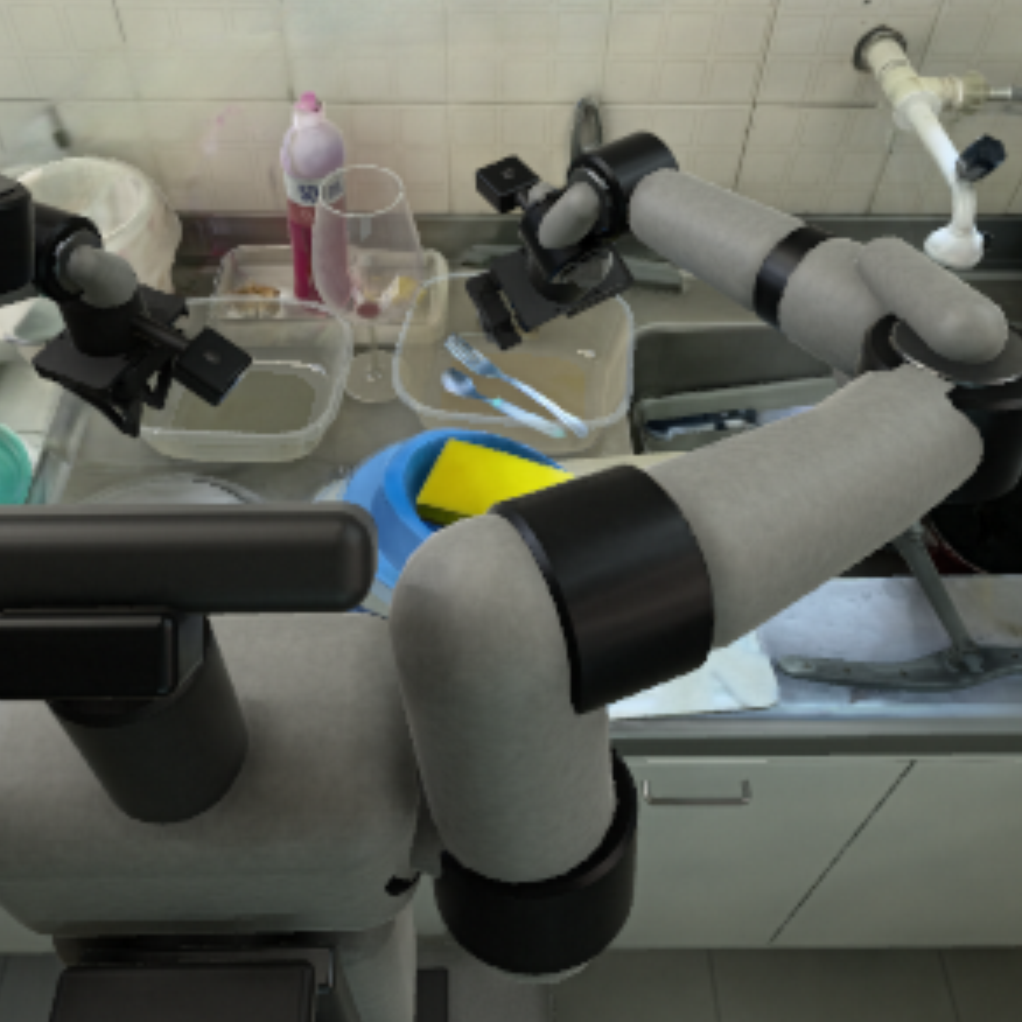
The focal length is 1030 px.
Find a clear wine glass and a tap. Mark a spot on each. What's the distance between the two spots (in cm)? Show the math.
Clear wine glass: at (355, 232), depth ≈ 89.3 cm
Tap: at (925, 92), depth ≈ 92.5 cm
Gap in the image plane ≈ 52.5 cm
Depth gap = 92.5 - 89.3 = 3.2 cm
Distance = √(gap in the image plane² + depth gap²) = √(52.5² + 3.2²) = 52.6 cm
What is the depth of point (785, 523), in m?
0.404
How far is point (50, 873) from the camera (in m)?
0.415
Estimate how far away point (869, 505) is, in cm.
42.7
